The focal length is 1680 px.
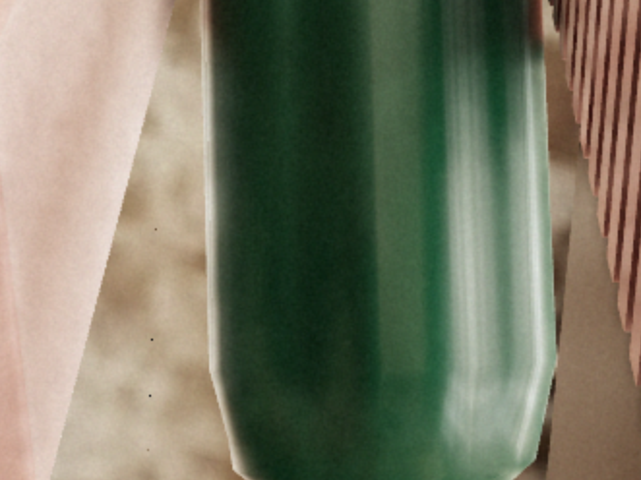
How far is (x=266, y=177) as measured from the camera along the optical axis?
0.10m

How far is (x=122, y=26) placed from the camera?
8.4 centimetres

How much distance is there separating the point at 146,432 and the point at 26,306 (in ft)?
0.41

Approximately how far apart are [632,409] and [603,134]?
2.98 inches

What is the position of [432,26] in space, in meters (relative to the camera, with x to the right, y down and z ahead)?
(0.006, -0.012, 0.094)

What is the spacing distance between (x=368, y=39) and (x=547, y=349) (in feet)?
0.07

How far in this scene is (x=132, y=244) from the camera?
0.18 metres

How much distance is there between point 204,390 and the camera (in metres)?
0.18

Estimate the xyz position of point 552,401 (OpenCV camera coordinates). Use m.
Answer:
(0.026, 0.018, 0.187)

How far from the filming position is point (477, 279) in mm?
95

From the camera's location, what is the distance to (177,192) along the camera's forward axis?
184 mm

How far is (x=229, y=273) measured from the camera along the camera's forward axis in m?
0.10

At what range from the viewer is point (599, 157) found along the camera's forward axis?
8.3 centimetres

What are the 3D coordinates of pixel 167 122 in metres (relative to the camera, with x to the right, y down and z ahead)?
(-0.017, -0.013, 0.184)

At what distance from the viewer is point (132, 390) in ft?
0.60
